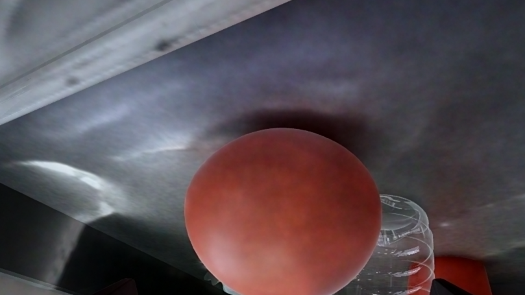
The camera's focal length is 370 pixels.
Input: How wide must the gripper open to fit around the red tomato at <267, 218>?
Output: 70 millimetres
Input: Need depth of the red tomato at <267, 218> from the camera.
Output: 123 millimetres
